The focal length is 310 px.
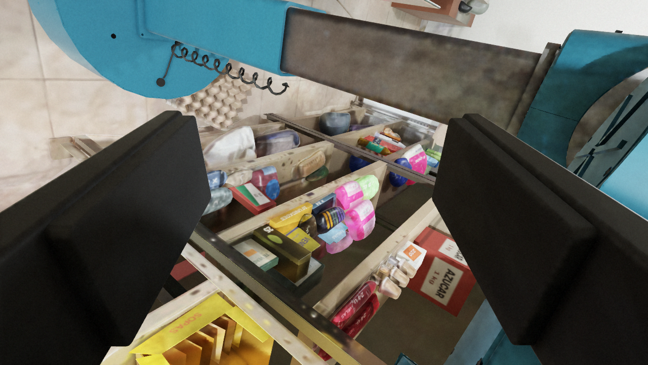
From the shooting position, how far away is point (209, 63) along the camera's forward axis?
1.138 metres

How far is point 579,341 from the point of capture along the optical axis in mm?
39

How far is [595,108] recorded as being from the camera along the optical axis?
0.296 meters

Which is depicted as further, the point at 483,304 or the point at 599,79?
the point at 599,79

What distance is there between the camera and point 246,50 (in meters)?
0.695

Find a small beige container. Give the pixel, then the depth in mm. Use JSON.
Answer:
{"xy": [383, 288], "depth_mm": 743}

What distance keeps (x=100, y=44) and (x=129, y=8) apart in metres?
0.130

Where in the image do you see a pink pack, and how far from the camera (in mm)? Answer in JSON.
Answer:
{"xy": [354, 220], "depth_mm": 1109}

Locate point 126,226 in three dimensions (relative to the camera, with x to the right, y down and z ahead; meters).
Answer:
(-0.029, 0.006, 0.045)

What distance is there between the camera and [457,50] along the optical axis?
45.4cm

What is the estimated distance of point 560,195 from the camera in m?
0.042

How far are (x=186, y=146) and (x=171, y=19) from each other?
3.125ft

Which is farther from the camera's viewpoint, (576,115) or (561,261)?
(576,115)

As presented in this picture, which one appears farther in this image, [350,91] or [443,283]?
[443,283]

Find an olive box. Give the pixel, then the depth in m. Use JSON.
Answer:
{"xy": [286, 250], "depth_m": 0.784}

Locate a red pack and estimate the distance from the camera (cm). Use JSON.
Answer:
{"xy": [345, 316], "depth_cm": 62.9}

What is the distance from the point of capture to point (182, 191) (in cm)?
6.3

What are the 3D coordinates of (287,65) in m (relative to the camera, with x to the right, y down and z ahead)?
(-0.075, -0.243, 0.648)

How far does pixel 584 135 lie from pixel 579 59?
0.101 metres

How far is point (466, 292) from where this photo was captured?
100.5 cm

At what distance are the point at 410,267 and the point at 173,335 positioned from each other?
1.866 feet
